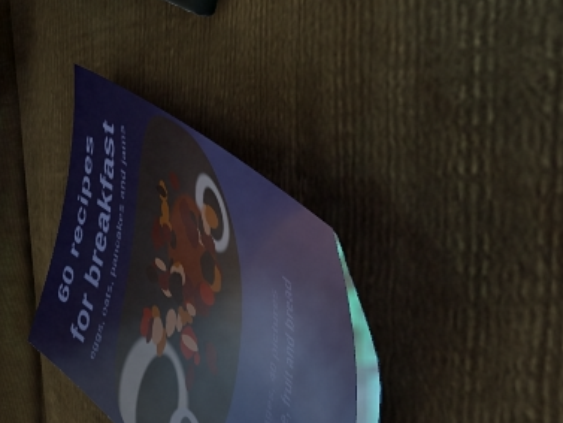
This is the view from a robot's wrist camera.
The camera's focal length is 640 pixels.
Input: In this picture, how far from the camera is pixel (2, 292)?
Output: about 47.5 cm
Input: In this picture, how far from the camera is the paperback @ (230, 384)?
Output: about 24.6 cm
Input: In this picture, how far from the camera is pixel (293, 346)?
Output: about 20.5 cm
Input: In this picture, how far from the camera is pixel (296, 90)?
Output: about 23.0 cm
